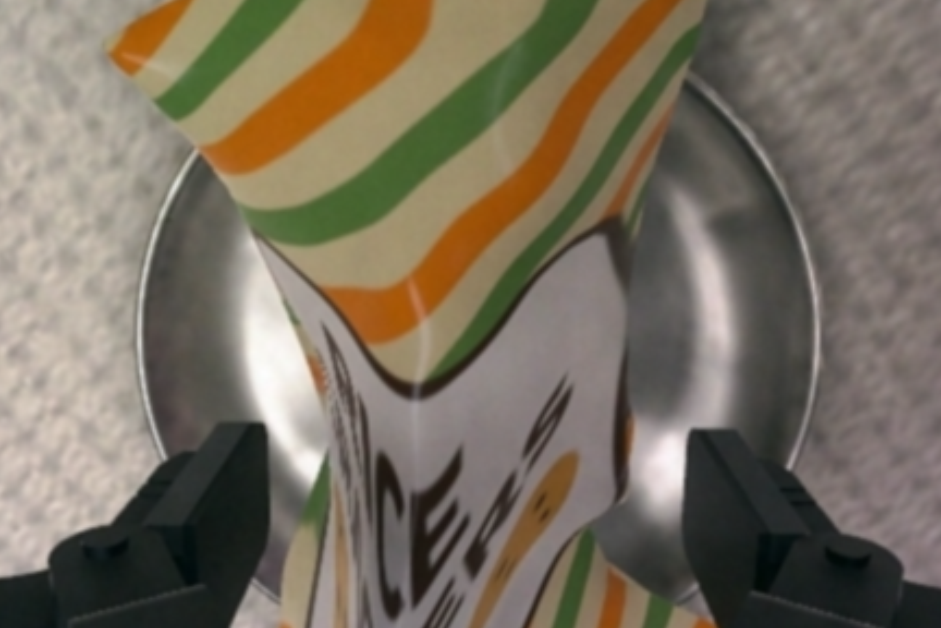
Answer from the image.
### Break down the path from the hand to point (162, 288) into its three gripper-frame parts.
64 mm to the left, 22 mm up, 42 mm forward

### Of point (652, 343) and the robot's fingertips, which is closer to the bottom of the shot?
the robot's fingertips

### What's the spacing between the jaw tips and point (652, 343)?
approx. 63 mm

